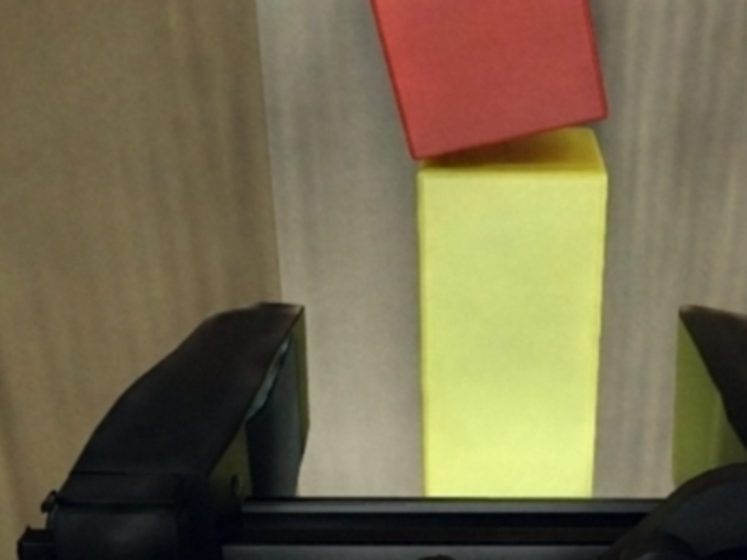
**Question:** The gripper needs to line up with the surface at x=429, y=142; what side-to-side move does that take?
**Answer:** 0.009 meters left or so.

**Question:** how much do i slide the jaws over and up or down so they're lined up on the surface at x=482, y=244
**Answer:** Correction is 0.001 meters left and 0.017 meters up.

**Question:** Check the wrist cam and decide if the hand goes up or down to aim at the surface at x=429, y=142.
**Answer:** Move the hand up.

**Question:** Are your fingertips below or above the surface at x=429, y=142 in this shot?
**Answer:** In the shot, the fingertips are below the surface at x=429, y=142.

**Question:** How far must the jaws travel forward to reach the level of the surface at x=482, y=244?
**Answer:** Close to 0.010 meters.

